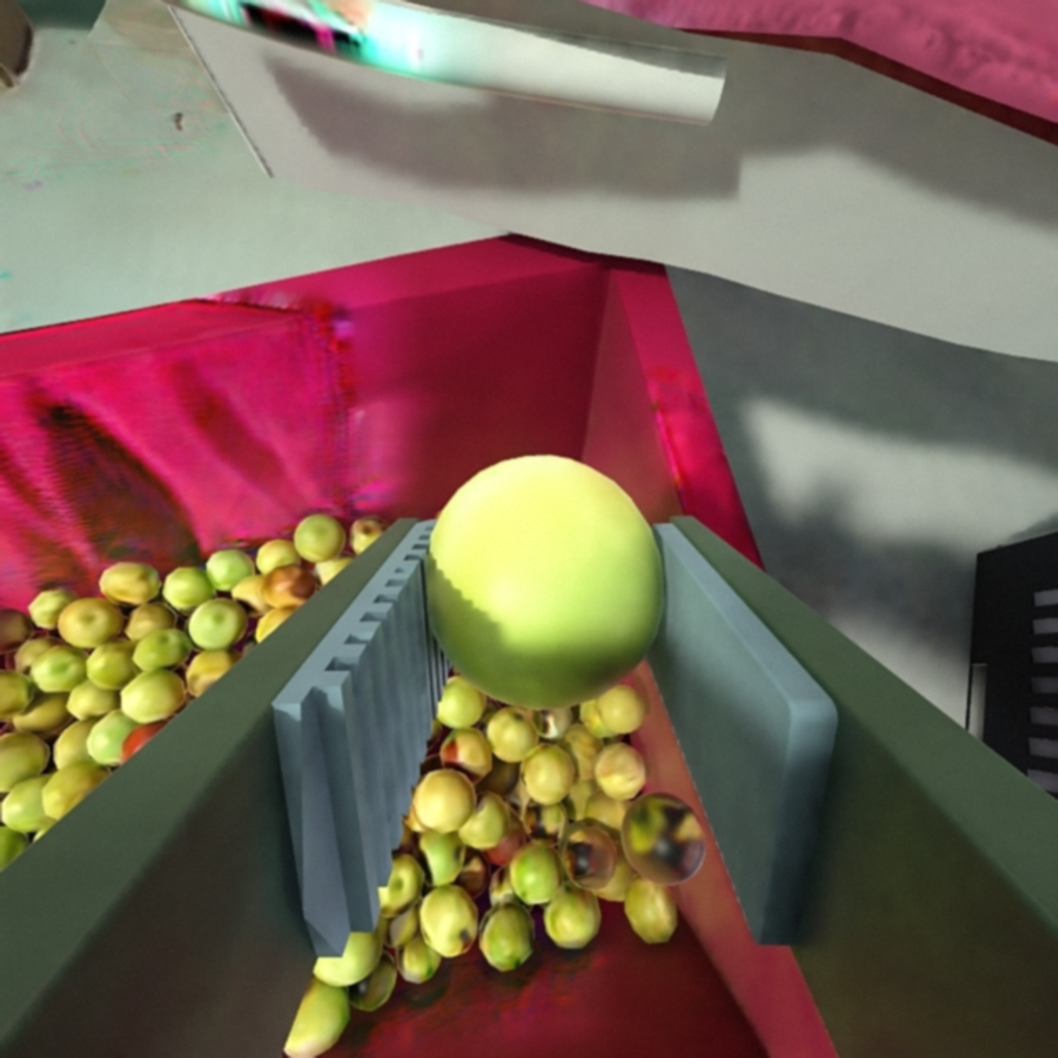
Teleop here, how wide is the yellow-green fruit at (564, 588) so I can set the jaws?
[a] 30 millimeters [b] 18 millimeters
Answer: a
